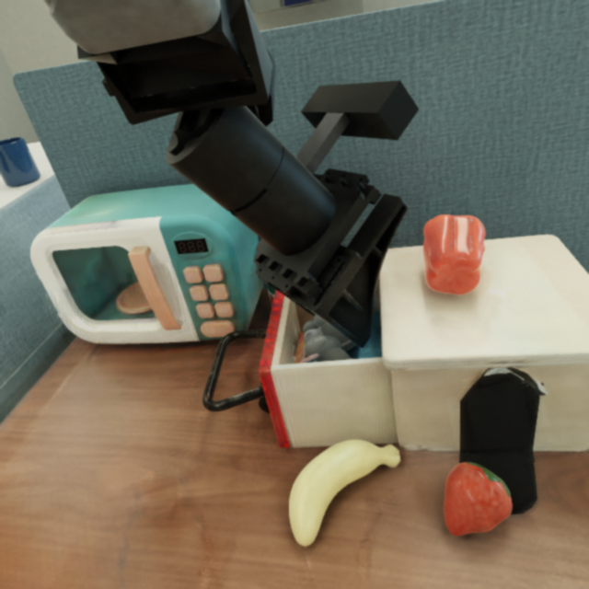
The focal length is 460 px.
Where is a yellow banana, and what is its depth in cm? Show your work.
Location: (307, 497)
Opposite edges: (290, 521), (374, 444)
Size in the image = √((374 − 290)² + (521 − 444)²) = 114 px
True size ≈ 8.1 cm
Distance from the camera = focal length × true size / size in the image = 460 × 8.1 / 114 = 32.7 cm
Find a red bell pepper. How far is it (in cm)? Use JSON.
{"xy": [444, 247], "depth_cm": 32.1}
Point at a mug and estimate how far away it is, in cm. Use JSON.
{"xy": [11, 155], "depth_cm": 102.8}
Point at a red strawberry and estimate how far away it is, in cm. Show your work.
Location: (479, 488)
Opposite edges: (444, 501), (509, 492)
Size in the image = √((509 − 444)² + (501 − 492)²) = 66 px
True size ≈ 3.9 cm
Distance from the camera = focal length × true size / size in the image = 460 × 3.9 / 66 = 27.2 cm
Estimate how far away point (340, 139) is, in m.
0.478
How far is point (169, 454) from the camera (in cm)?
38.9
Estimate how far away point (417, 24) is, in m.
0.411
